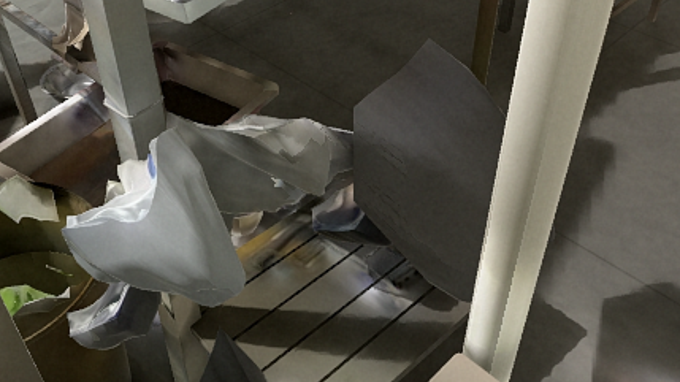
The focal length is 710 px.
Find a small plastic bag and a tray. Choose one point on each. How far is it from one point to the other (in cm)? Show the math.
Small plastic bag: pixel (94, 325), depth ≈ 77.6 cm
Tray: pixel (51, 141), depth ≈ 140.2 cm
Gap in the image plane ≈ 36.2 cm
Depth gap = 140.2 - 77.6 = 62.6 cm
Distance = √(gap in the image plane² + depth gap²) = √(36.2² + 62.6²) = 72.3 cm
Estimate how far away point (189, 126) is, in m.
0.796
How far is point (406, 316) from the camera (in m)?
1.034
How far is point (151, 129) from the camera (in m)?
0.789
